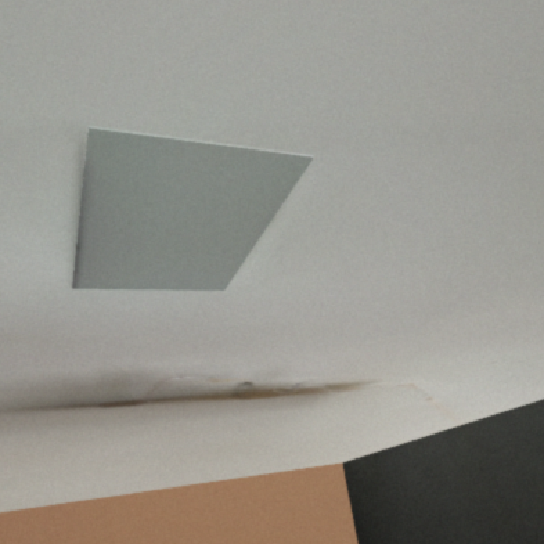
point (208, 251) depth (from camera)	24.8 centimeters.
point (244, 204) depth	21.5 centimeters.
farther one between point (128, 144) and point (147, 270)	Point (147, 270).
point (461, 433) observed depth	95.5 centimeters.
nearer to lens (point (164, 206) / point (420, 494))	Point (164, 206).
